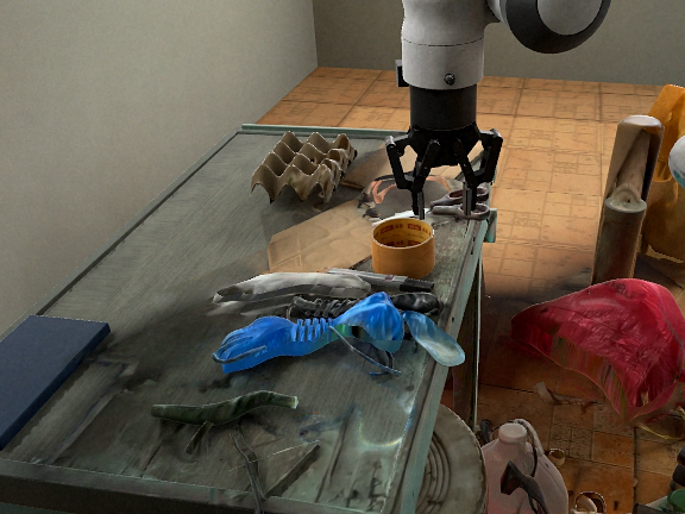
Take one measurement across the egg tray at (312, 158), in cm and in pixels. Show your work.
Physical size ≈ 12.9 cm
Opposite edges: (259, 165), (345, 171)
Size in pixels = √((345 - 259)² + (171 - 165)²) = 86 px
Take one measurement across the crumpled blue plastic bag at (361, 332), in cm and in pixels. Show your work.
Physical size ≈ 22.7 cm
Opposite edges: (234, 331), (448, 334)
Size in pixels = √((448 - 234)² + (334 - 331)²) = 214 px
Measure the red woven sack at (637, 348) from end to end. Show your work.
Physical size ≈ 32.2 cm
Opposite edges: (565, 295), (679, 380)
Size in pixels = √((679 - 565)² + (380 - 295)²) = 142 px
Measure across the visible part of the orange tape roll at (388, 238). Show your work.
Physical size ≈ 7.6 cm
Opposite edges: (371, 248), (433, 248)
Size in pixels = 433 - 371 = 62 px
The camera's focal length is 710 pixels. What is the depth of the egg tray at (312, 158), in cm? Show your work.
Depth = focal length × physical size / size in pixels = 710 × 12.9 / 86 = 106.5 cm
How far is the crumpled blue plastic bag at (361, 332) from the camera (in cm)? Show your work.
Depth = focal length × physical size / size in pixels = 710 × 22.7 / 214 = 75.3 cm
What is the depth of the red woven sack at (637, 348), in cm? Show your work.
Depth = focal length × physical size / size in pixels = 710 × 32.2 / 142 = 161.0 cm
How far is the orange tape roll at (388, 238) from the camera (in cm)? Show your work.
Depth = focal length × physical size / size in pixels = 710 × 7.6 / 62 = 87.0 cm
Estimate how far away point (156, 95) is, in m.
2.431
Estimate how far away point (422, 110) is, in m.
0.765
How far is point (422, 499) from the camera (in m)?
0.861
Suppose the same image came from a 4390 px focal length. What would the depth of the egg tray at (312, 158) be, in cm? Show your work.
Depth = focal length × physical size / size in pixels = 4390 × 12.9 / 86 = 658.5 cm
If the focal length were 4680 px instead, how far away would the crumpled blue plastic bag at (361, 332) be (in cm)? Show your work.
Depth = focal length × physical size / size in pixels = 4680 × 22.7 / 214 = 496.4 cm
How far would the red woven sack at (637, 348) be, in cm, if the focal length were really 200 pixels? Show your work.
Depth = focal length × physical size / size in pixels = 200 × 32.2 / 142 = 45.4 cm
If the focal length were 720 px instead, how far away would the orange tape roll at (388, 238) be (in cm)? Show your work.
Depth = focal length × physical size / size in pixels = 720 × 7.6 / 62 = 88.3 cm
